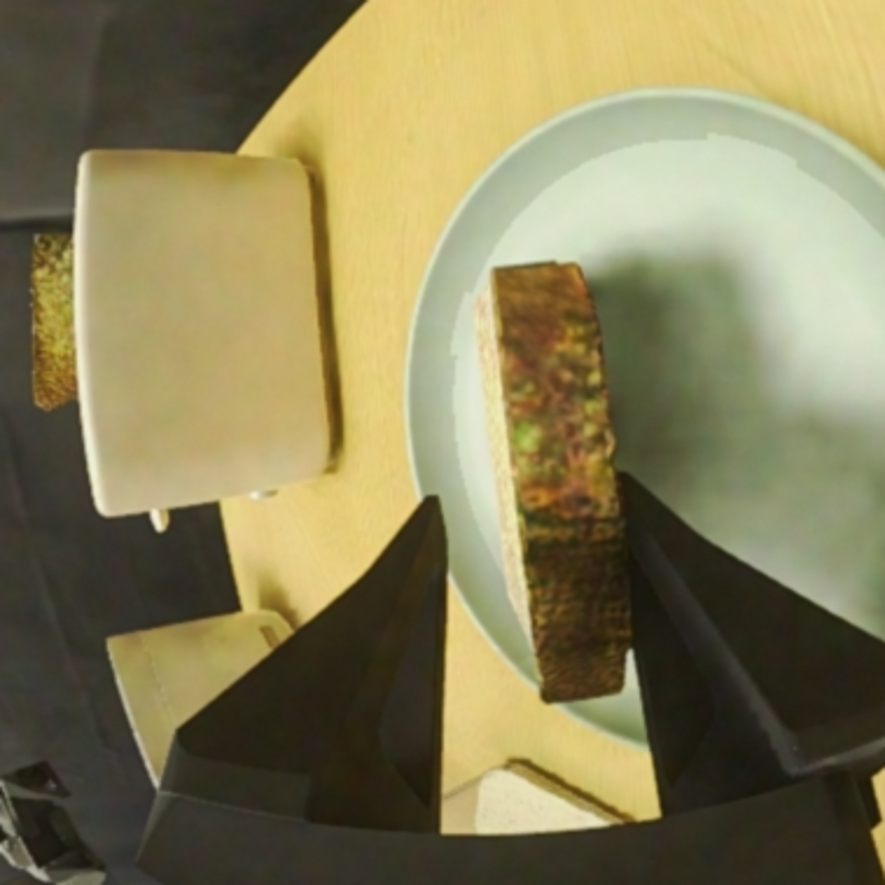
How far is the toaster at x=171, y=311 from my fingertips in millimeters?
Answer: About 252 millimetres.
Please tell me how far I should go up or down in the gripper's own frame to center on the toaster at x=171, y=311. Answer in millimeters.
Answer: Down 24 millimetres.
